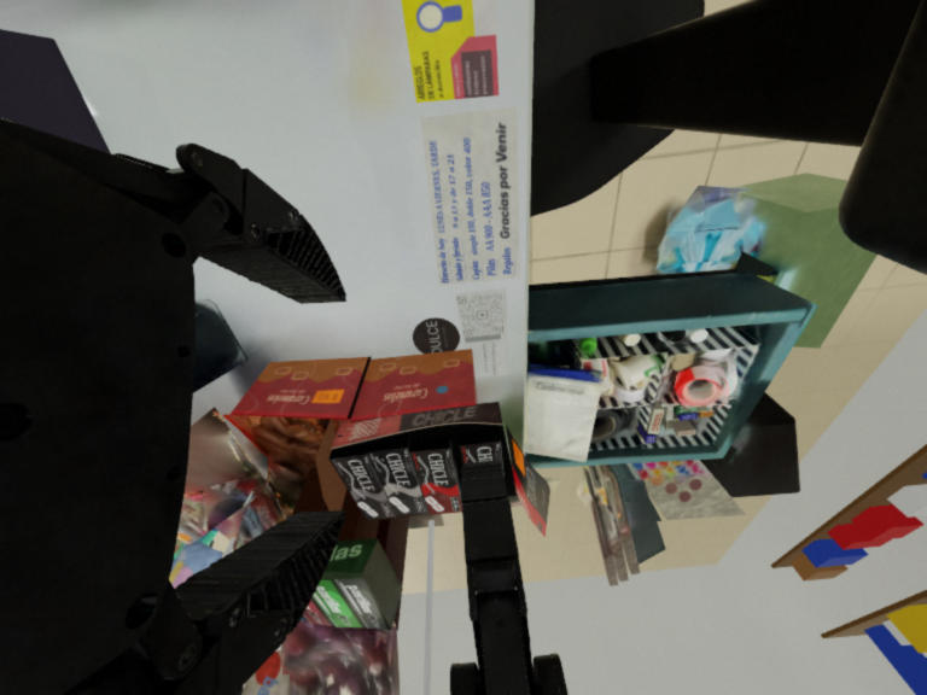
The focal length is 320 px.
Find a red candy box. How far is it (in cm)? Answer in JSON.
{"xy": [385, 383], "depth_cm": 30.2}
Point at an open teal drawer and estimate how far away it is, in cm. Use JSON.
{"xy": [674, 299], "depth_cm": 39.2}
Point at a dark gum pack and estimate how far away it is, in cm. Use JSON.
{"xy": [359, 471], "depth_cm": 26.3}
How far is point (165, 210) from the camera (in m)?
0.090
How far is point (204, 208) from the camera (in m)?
0.089
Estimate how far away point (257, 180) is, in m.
0.111
